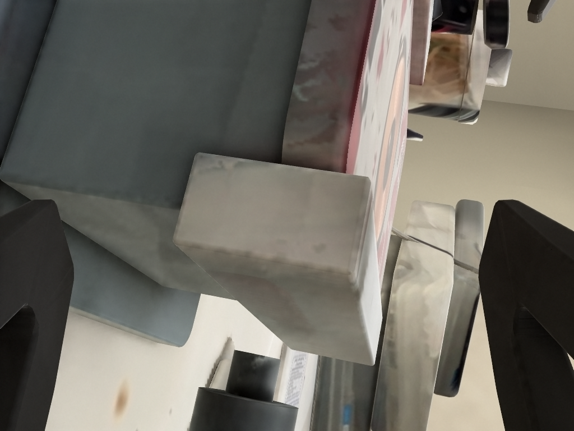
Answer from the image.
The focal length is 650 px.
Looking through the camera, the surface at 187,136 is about 108 mm away.
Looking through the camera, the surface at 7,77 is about 111 mm away.
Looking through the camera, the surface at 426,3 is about 166 mm away.
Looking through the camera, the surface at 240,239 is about 83 mm away.
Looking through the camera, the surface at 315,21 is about 89 mm away.
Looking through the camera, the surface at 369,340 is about 137 mm away.
